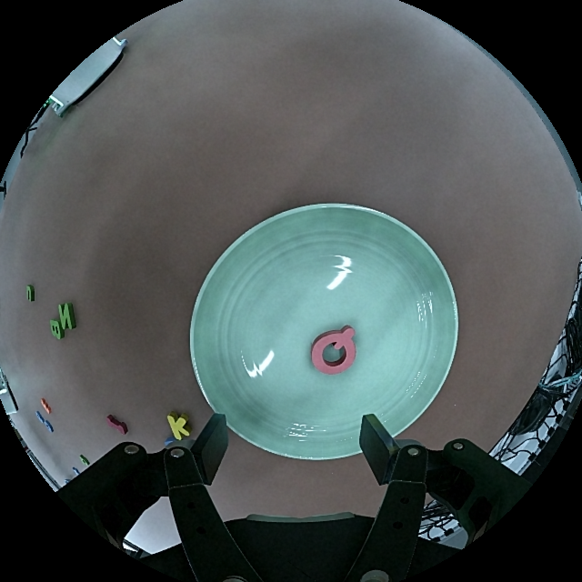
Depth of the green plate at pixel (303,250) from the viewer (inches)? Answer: Around 5.8 in
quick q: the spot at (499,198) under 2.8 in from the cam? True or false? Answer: False
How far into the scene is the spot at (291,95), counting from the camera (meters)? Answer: Around 0.138 m
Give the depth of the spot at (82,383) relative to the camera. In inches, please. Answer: Around 6.7 in
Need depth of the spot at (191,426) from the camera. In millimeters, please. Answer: Around 170 mm
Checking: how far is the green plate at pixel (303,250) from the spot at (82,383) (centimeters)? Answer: Around 32.9 cm
